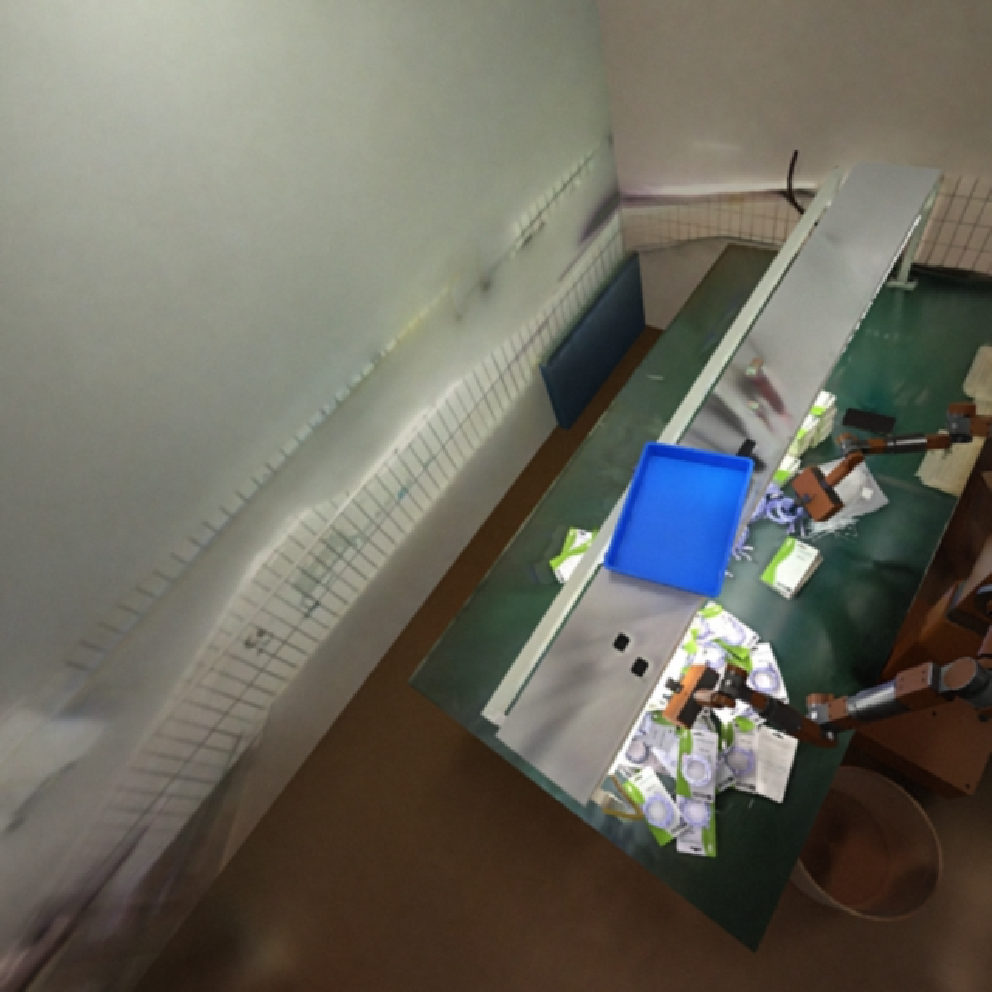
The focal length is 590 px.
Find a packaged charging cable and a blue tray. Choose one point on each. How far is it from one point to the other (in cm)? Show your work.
Packaged charging cable: pixel (746, 741), depth ≈ 168.9 cm
Blue tray: pixel (685, 512), depth ≈ 164.5 cm
Difference across the image ≈ 68.4 cm
Depth difference = 168.9 - 164.5 = 4.4 cm
Total distance = sqrt(difference across the image^2 + depth difference^2) = sqrt(68.4^2 + 4.4^2) = 68.5 cm
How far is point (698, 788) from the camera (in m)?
1.637
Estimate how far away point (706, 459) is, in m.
1.687
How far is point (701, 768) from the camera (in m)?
1.651
